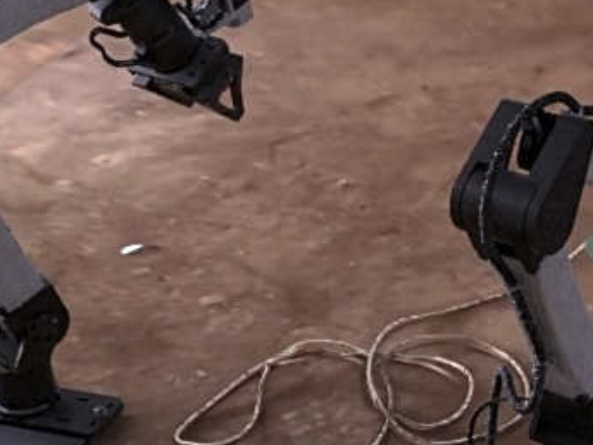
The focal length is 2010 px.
**Question:** Which has the larger distance to the camera, the spot at pixel (x=449, y=2) or the spot at pixel (x=24, y=432)?
**Answer:** the spot at pixel (x=449, y=2)

**Question:** How do the spot at pixel (x=497, y=356) and the spot at pixel (x=542, y=390) compare, which is closer to the camera?
**Answer:** the spot at pixel (x=542, y=390)

**Question:** Give me the depth of the spot at pixel (x=71, y=368).
**Answer:** 7 feet

**Question:** What's the z-distance of the spot at pixel (x=116, y=418) from the camera?
**Answer:** 7 feet

**Question:** Depth reading at the spot at pixel (x=162, y=171)?
**Answer:** 9 feet

